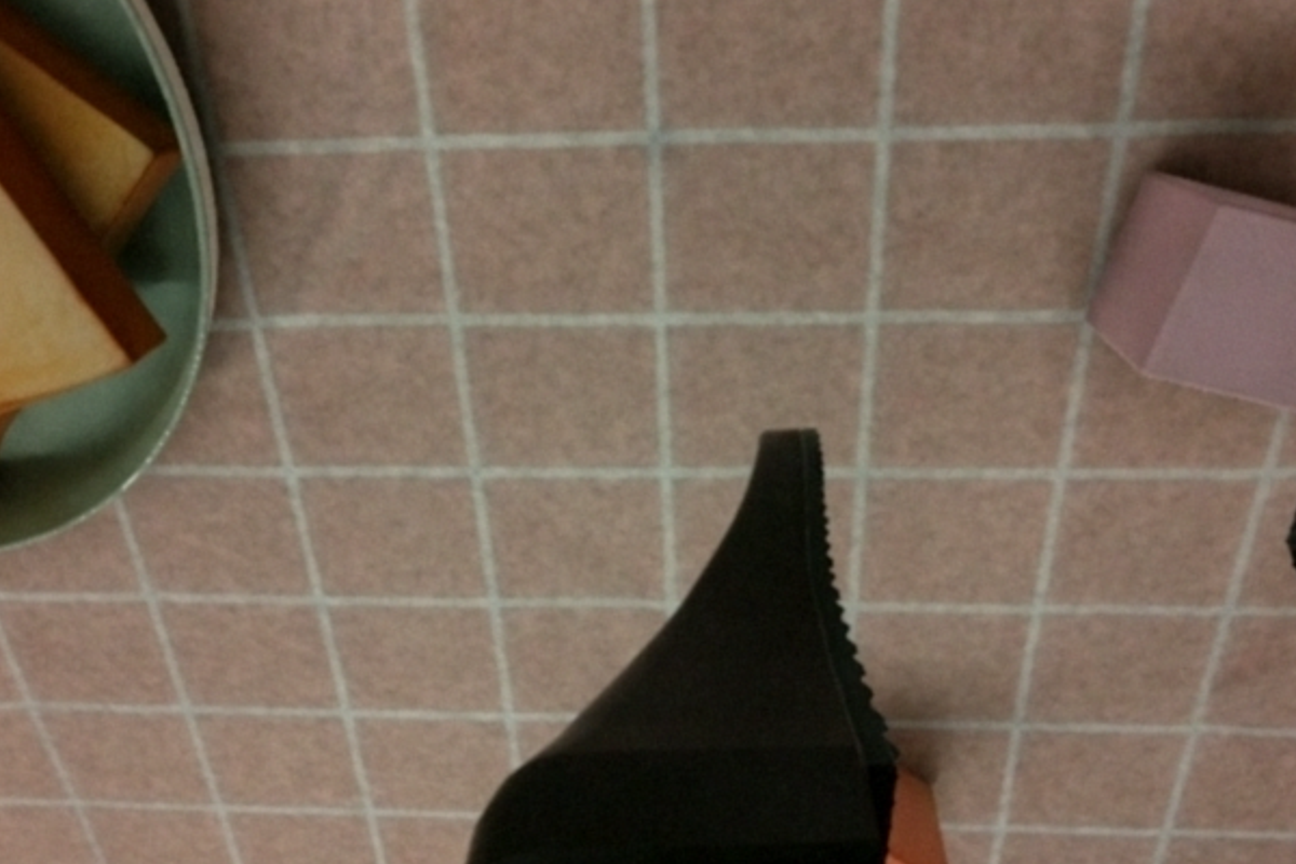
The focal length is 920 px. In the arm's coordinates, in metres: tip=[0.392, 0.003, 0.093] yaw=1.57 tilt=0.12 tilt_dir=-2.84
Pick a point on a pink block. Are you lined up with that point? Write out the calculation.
Pink block: at (1258, 327)
Where the gripper would land: (933, 287)
Gap right in the picture: about 0.052 m
Gap up in the picture: about 0.001 m
Picture right, in the arm's axes = (cos(yaw), sin(yaw)) = (cos(1.57), sin(1.57)) = (0.001, 1.000)
Picture up, in the arm's axes = (-sin(yaw), cos(yaw)) = (-1.000, 0.001)
Move = gap right * picture right + gap up * picture up = 0.052 * (0.001, 1.000) + 0.001 * (-1.000, 0.001) = (-0.001, 0.052) m
Target = tip + move = (0.392, 0.003) + (-0.001, 0.052) = (0.391, 0.055) m
Length of the move = sqrt((-0.001)^2 + 0.052^2) = 0.052 m
Lined up (within 0.02 m)? 0.052 >= 0.02, so no
